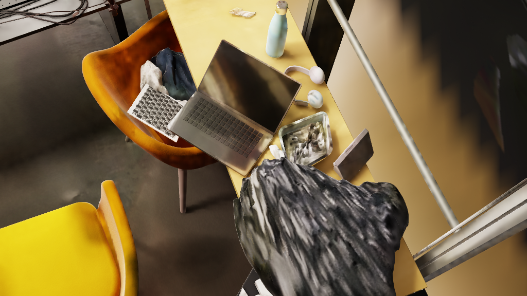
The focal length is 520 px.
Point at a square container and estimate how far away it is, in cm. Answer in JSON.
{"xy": [311, 142], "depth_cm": 176.0}
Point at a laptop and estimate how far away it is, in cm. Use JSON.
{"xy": [236, 116], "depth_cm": 180.9}
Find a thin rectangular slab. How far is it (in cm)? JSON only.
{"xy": [353, 153], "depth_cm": 172.0}
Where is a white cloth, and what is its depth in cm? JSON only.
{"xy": [150, 75], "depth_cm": 209.4}
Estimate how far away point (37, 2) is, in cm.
196.9
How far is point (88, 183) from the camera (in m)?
2.44
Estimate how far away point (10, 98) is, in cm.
259.9
